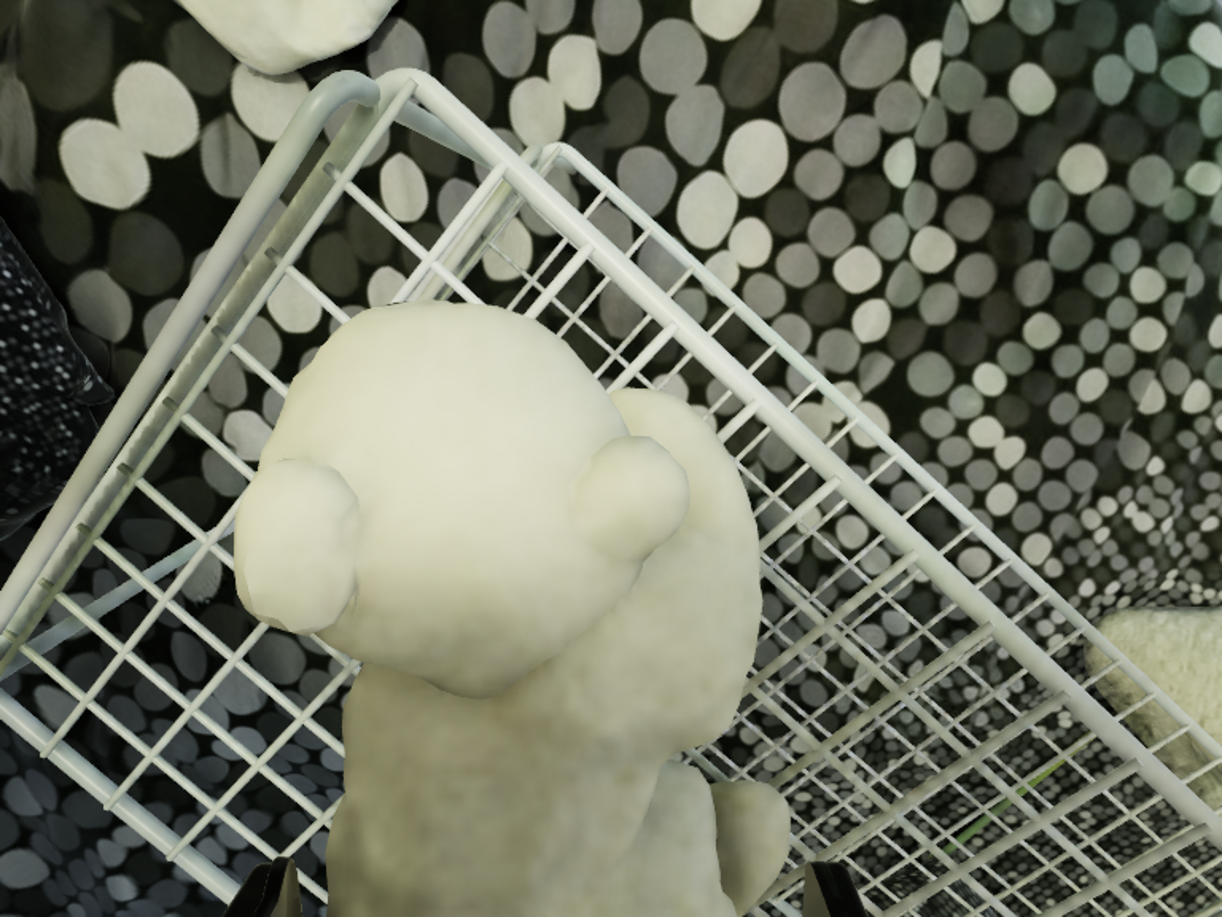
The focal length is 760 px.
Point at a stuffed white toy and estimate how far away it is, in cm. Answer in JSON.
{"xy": [622, 537], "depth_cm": 13.2}
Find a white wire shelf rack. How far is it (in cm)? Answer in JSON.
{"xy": [543, 166], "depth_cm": 35.3}
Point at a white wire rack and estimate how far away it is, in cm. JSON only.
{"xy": [320, 190], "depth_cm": 18.6}
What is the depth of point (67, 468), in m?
0.53
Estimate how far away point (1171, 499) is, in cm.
52.4
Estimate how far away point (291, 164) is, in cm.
16.8
